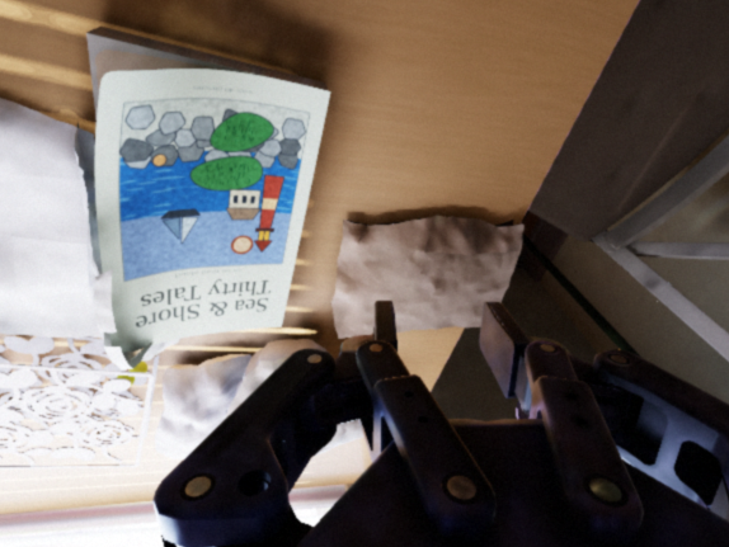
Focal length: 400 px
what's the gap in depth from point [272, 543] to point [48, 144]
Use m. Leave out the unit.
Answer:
0.169
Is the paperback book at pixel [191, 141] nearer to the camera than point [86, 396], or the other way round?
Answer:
paperback book at pixel [191, 141]
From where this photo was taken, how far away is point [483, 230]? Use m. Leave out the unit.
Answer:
0.340
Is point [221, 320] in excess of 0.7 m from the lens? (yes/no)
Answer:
no
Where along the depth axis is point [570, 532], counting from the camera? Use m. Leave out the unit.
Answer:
0.068
